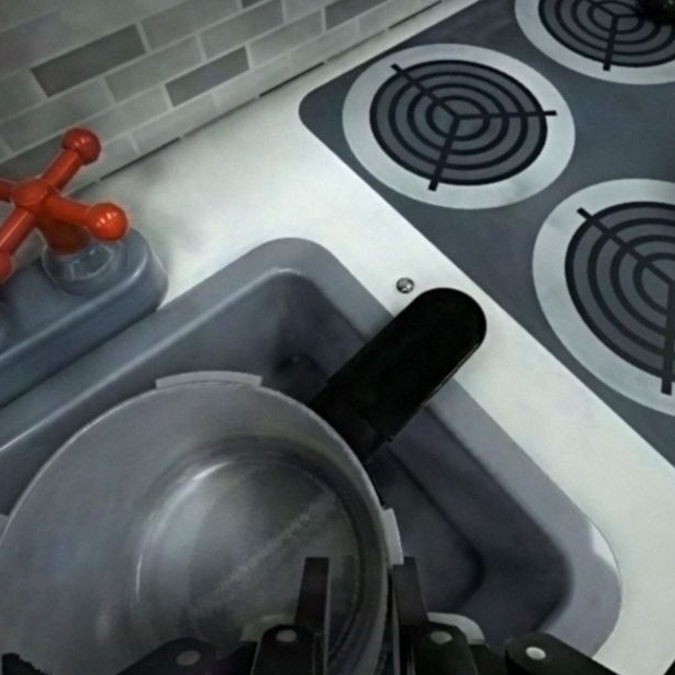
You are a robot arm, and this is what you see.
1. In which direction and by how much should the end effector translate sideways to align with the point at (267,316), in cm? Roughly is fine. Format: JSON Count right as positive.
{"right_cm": -4}
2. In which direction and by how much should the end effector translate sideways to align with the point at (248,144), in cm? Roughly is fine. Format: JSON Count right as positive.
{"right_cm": -5}
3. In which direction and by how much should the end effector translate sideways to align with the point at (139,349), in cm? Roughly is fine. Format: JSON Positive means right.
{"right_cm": -9}
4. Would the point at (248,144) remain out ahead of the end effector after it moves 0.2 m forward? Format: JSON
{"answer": false}
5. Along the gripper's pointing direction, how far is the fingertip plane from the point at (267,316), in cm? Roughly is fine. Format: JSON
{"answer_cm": 8}
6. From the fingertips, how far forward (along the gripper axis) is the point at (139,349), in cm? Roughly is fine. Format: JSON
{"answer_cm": 4}
